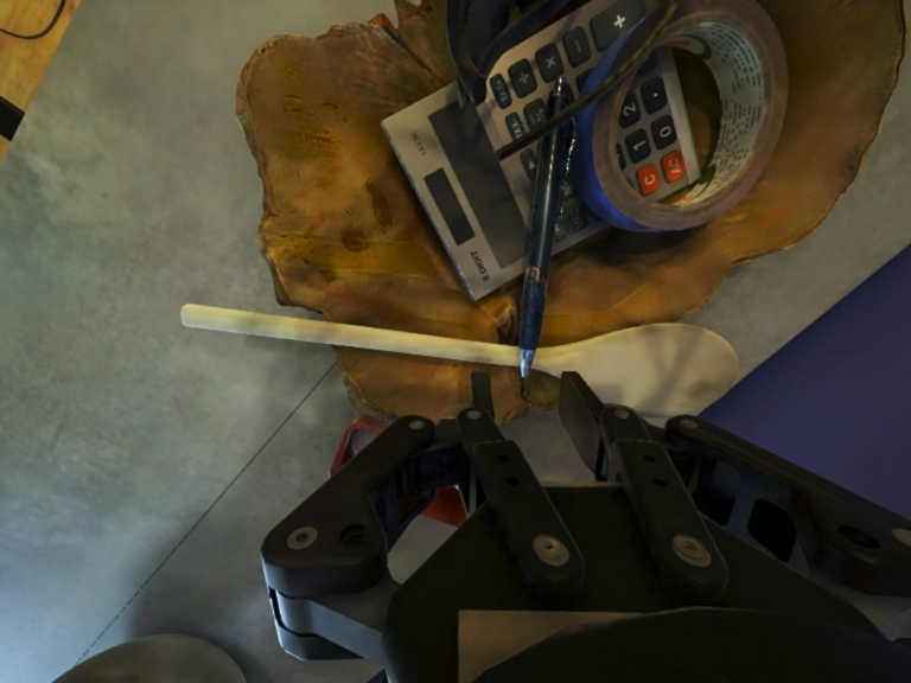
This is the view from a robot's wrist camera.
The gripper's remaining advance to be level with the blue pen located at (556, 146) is 43 millimetres.
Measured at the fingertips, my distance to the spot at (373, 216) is 121 millimetres.
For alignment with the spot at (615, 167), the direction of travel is right.
